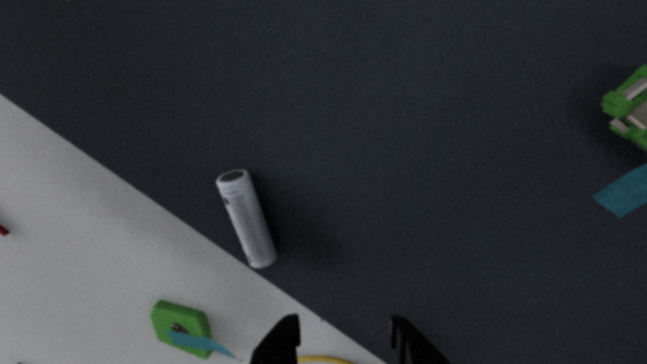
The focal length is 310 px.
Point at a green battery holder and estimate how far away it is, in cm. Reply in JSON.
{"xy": [644, 93], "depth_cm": 9.1}
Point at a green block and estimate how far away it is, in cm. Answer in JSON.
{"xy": [192, 335], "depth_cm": 21.6}
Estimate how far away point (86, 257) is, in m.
0.20
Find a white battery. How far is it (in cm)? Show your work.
Location: (263, 255)
Endpoints: (230, 171), (263, 266)
Apparent size = √((263 − 230)² + (266 − 171)²) = 101 px
Physical size ≈ 5.0 cm
Depth = focal length × physical size / apparent size = 310 × 5.0 / 101 = 15.3 cm
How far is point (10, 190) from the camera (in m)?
0.18
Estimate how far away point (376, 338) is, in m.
0.20
